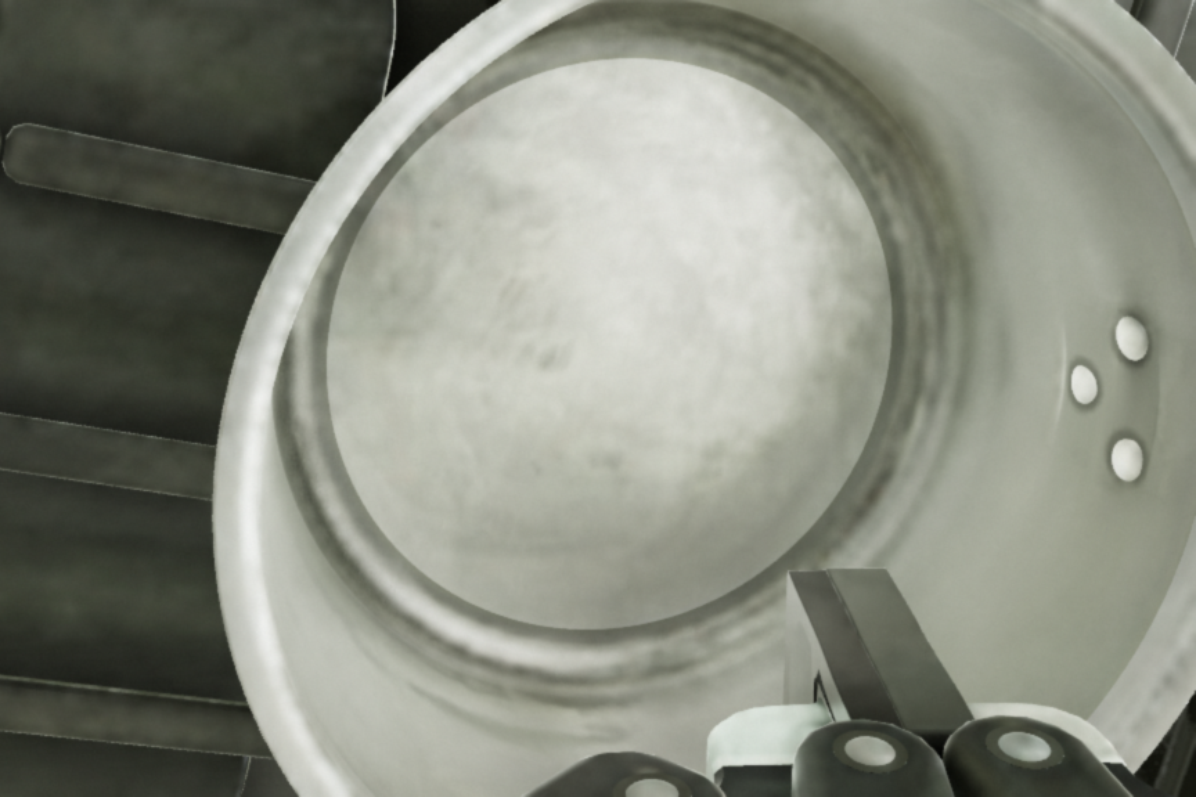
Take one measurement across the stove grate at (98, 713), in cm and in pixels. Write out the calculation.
Real size ≈ 1.0 cm
Opposite edges: (96, 739), (101, 686)
Size in pixels = √((101 - 96)² + (739 - 686)²) = 53 px
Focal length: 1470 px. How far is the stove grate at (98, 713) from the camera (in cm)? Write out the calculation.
Depth = focal length · real size / size in pixels = 1470 · 1.0 / 53 = 27.7 cm
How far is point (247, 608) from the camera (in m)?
0.190
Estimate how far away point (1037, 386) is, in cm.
26.0
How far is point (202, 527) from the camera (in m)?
0.304
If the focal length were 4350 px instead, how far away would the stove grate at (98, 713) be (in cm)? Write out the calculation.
Depth = focal length · real size / size in pixels = 4350 · 1.0 / 53 = 82.1 cm
